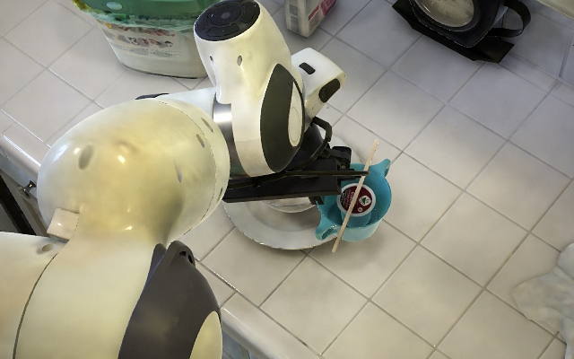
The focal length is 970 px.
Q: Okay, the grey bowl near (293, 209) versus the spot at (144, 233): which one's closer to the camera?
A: spot at (144, 233)
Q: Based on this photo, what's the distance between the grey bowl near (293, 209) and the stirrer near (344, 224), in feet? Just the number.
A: 0.5
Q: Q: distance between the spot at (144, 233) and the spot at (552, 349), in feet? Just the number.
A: 2.6
